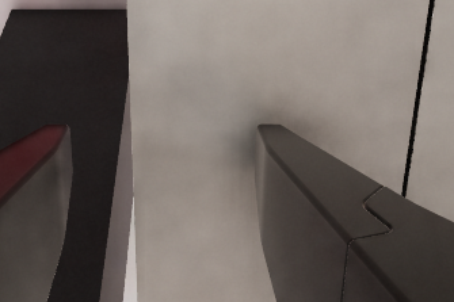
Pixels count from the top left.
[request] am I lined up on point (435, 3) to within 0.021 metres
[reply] no
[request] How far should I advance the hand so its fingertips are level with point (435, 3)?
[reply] 0.5 centimetres
